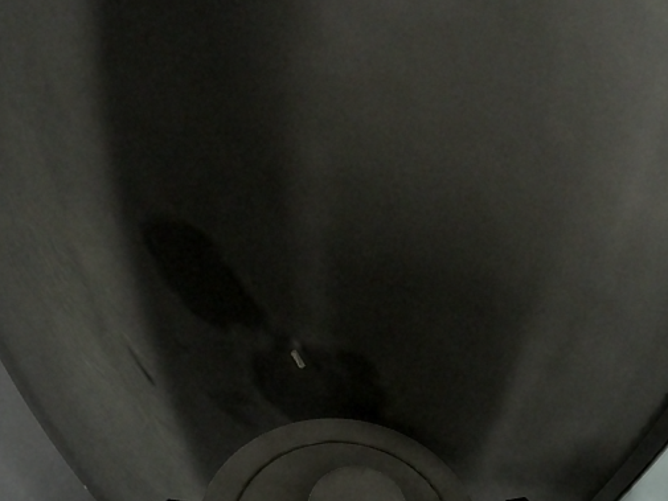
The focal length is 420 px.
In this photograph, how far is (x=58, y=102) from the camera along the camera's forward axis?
0.456 feet

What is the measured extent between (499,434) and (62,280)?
23.0 cm

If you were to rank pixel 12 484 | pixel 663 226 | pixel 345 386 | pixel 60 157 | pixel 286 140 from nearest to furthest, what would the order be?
pixel 663 226, pixel 286 140, pixel 345 386, pixel 60 157, pixel 12 484

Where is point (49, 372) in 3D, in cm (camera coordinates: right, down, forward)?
(-28.0, 11.6, 33.7)

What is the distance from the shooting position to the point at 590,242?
0.244ft

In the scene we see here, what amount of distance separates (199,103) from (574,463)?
0.15m

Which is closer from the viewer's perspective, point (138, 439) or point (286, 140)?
point (286, 140)

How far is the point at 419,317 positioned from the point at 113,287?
14.3cm

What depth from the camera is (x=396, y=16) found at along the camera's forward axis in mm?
74

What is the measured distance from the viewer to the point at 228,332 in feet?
0.47

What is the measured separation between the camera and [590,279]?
0.254 feet

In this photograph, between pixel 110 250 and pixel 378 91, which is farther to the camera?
pixel 110 250

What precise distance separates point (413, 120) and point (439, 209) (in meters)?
0.02

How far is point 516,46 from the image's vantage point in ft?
0.22

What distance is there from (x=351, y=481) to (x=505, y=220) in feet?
0.22

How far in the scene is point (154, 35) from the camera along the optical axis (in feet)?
0.34

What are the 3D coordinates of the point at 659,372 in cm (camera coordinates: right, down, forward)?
(7.7, 2.8, 7.6)

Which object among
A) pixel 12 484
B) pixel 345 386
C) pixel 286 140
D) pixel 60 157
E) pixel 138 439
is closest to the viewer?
pixel 286 140

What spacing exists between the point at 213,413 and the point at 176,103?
0.453 feet

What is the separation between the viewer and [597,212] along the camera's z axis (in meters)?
0.07

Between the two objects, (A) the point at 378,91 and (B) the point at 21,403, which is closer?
(A) the point at 378,91

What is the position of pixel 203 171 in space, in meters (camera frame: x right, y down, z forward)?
(-0.038, -0.023, 0.116)

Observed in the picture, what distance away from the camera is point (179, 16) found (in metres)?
0.10
